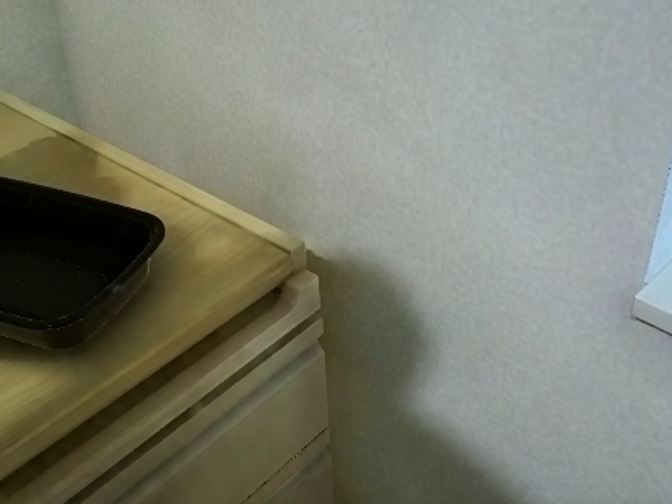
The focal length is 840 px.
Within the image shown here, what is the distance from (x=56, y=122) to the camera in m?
0.894

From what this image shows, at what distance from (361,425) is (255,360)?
297mm

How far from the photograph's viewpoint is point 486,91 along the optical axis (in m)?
0.611

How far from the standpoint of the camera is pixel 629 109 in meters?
0.536

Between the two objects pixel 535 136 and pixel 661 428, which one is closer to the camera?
pixel 535 136

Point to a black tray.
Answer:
(17, 251)

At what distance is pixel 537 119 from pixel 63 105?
716mm

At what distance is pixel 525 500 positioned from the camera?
0.799m

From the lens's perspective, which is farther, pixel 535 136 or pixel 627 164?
pixel 535 136

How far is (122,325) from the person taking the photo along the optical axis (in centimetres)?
63.5

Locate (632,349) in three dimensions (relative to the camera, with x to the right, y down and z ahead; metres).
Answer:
(0.219, 0.072, 0.623)

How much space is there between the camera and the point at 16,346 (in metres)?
0.621

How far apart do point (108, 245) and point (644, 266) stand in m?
0.421

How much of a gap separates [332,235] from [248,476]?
242 mm

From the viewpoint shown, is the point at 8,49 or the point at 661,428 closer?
the point at 661,428

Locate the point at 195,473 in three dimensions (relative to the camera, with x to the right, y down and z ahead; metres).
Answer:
(-0.113, 0.177, 0.676)

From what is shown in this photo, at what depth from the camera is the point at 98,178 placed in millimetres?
808

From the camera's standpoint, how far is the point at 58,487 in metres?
0.562
